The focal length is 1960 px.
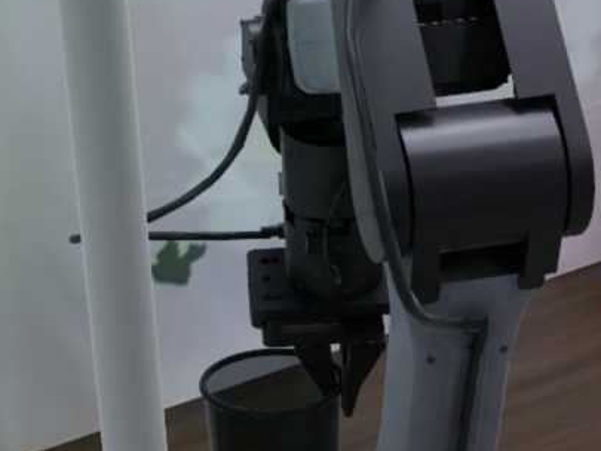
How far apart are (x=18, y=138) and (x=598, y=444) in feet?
1.525

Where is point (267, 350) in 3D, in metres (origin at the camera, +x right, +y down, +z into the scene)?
(-0.020, 0.079, 1.229)

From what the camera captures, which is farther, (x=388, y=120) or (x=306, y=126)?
(x=306, y=126)

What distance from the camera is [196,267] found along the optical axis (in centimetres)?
145.7

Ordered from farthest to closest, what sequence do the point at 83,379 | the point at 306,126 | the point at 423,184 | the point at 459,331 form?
the point at 83,379, the point at 306,126, the point at 459,331, the point at 423,184

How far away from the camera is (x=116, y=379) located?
650 millimetres

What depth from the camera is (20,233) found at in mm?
1365

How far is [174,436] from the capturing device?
1.449 meters

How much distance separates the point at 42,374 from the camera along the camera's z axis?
1418 mm

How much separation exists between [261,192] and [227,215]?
0.031 m

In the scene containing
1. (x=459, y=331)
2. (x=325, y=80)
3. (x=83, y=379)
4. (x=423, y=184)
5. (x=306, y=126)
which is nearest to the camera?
(x=423, y=184)

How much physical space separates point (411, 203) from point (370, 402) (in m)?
0.692

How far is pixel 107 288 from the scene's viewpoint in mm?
638

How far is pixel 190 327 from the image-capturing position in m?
1.477

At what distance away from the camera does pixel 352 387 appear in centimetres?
117.3

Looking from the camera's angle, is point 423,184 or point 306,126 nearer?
point 423,184

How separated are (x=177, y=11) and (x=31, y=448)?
0.342 meters

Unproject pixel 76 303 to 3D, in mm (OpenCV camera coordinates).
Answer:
(-162, 56, 1413)

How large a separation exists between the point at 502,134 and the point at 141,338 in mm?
227

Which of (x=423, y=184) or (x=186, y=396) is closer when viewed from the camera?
(x=423, y=184)

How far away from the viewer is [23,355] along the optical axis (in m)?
1.403

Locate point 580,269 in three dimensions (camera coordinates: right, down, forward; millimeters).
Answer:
(243, 38, 1700)

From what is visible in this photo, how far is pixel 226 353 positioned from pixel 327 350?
376 mm
